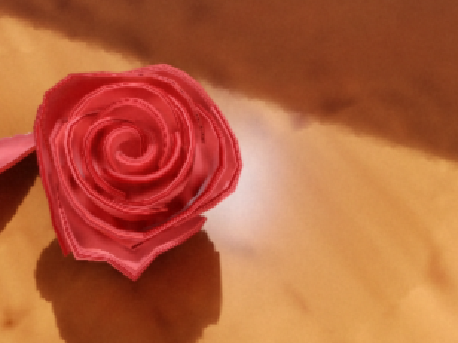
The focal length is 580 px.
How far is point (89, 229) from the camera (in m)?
0.096
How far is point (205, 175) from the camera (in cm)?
9.2
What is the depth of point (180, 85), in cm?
9.3
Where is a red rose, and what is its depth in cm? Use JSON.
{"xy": [106, 155], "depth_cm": 8.7}
